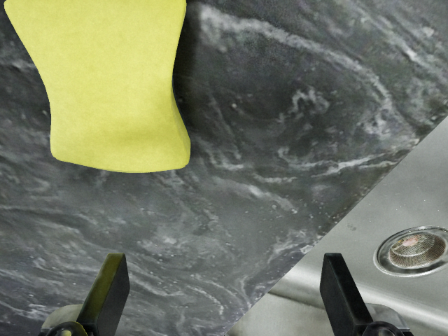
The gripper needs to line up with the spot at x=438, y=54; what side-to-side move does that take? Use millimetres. 110 millimeters right
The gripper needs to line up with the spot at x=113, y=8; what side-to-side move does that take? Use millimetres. 47 millimeters left
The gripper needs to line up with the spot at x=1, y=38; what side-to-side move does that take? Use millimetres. 117 millimeters left
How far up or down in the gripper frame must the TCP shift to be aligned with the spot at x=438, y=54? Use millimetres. 84 millimeters up
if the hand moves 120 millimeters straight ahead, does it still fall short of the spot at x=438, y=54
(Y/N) N
